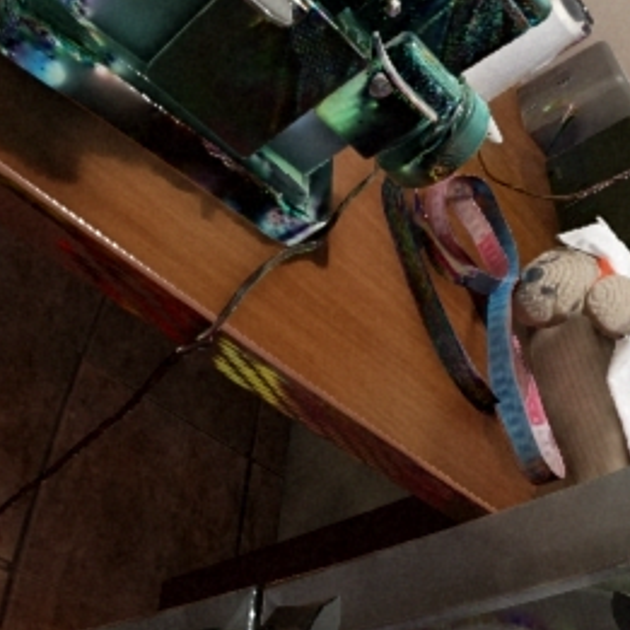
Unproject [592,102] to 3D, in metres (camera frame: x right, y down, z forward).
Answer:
(0.391, -0.315, 0.931)

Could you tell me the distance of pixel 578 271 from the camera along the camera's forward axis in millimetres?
555

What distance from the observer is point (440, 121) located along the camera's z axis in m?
0.366

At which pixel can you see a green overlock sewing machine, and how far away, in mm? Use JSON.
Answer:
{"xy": [322, 1], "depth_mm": 303}

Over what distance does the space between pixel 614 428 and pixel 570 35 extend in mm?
396

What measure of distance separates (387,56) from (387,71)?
0.011 metres

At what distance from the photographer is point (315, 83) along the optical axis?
32.5 cm

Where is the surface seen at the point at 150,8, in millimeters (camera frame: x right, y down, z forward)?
(-81, -148, 314)

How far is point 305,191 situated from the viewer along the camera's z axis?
39.9 cm

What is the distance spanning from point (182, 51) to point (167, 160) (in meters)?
0.056

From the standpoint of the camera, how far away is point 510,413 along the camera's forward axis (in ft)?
1.553

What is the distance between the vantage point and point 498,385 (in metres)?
0.482

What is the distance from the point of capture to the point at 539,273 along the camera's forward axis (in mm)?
566

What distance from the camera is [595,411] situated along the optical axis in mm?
521
